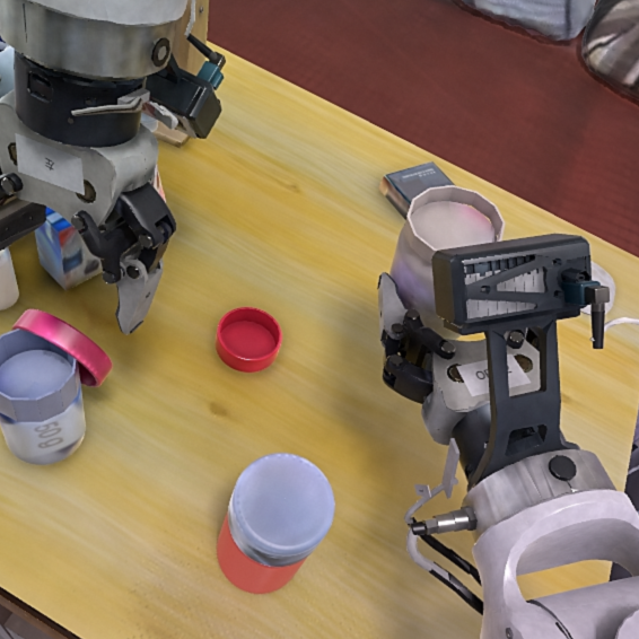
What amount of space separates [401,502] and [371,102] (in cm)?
87.7

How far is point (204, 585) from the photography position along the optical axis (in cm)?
41.7

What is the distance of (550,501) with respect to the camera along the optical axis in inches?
11.60

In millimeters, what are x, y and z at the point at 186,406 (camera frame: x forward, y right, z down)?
(488, -101, 67)

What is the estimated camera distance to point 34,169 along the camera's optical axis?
12.30 inches

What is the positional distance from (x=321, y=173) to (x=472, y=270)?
427 mm

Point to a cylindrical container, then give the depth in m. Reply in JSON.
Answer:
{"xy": [43, 421], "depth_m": 0.389}

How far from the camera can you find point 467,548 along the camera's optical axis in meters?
0.475

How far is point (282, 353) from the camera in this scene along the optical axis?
537 mm

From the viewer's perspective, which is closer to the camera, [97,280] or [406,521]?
[406,521]

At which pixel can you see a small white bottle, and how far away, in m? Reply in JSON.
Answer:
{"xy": [0, 273], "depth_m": 0.467}

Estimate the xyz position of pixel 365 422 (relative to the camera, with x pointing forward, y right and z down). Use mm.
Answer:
(517, 37, 83)

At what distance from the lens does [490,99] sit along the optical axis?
1277mm

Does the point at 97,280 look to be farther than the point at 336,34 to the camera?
No

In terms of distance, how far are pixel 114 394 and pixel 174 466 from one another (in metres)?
0.074

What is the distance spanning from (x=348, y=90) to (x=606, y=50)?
0.602 meters

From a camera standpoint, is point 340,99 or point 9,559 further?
point 340,99

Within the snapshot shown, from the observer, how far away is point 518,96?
4.296 feet

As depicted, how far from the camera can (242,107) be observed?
0.718m
